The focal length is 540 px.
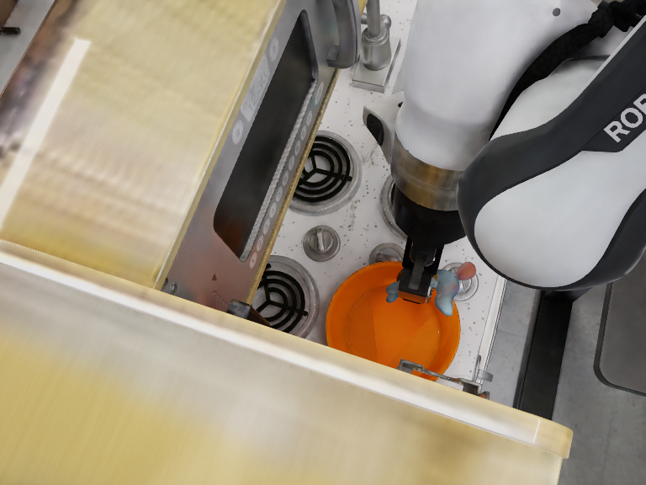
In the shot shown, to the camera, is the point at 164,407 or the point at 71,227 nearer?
the point at 164,407

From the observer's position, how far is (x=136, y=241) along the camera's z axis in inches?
12.57

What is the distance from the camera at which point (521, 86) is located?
1.081 ft

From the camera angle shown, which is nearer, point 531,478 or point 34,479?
point 531,478

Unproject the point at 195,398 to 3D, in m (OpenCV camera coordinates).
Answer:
(-0.062, 0.076, 0.264)

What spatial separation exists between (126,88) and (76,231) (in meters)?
0.101

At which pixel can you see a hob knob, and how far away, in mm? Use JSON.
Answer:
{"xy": [321, 240], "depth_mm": 734}

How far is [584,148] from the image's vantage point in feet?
0.779

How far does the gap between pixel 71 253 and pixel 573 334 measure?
1.156 metres

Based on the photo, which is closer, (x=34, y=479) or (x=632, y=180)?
(x=632, y=180)

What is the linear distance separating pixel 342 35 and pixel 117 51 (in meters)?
0.197

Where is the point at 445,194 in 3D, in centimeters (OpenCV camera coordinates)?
(9.3, -3.7, 41.1)

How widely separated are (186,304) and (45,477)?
0.107 meters

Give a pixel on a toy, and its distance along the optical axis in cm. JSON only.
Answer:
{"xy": [442, 280], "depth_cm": 57.6}

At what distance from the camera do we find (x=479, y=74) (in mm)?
326

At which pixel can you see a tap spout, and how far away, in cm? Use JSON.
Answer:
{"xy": [372, 24], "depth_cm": 74.2}

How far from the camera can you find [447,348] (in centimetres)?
63.7

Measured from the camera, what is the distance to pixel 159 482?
0.832 ft

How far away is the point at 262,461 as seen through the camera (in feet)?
0.824

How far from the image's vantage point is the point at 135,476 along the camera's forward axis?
0.840ft
